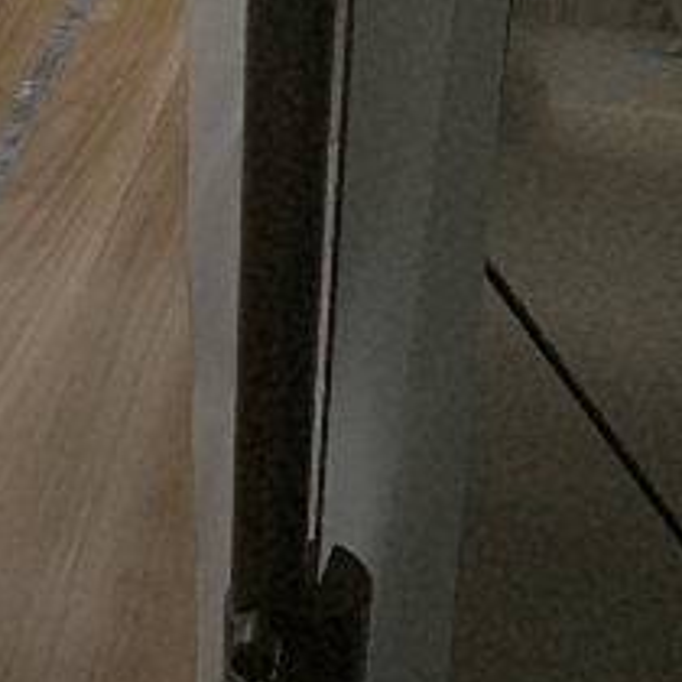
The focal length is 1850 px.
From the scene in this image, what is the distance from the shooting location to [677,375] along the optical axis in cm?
258.5

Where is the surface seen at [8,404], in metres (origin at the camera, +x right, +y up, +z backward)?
(-0.191, -0.037, -1.062)

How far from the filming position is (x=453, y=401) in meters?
0.74

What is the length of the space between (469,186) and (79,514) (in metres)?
0.40

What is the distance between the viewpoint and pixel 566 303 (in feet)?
8.88

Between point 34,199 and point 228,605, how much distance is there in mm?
727

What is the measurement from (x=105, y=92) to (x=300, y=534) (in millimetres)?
881

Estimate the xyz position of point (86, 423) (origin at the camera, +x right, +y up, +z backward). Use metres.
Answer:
(-0.145, -0.047, -1.053)

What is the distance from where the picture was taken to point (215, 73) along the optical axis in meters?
0.51

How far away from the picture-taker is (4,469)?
3.336 feet

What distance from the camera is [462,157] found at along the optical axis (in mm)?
653

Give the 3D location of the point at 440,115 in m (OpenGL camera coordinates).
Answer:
(0.032, 0.073, -0.603)

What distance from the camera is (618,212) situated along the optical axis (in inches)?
114.68

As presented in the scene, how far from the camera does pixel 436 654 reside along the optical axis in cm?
83.1

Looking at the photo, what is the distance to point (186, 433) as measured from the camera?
3.453 ft
